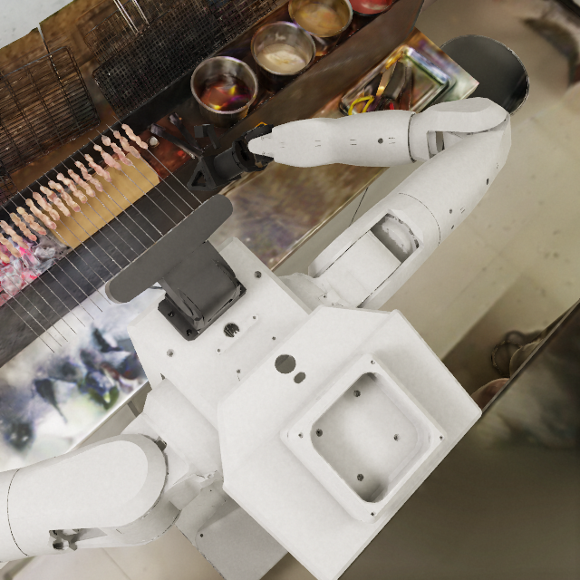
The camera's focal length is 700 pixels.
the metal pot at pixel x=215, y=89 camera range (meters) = 1.7
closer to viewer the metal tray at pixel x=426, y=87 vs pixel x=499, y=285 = metal tray at pixel x=426, y=87
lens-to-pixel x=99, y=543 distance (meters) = 0.9
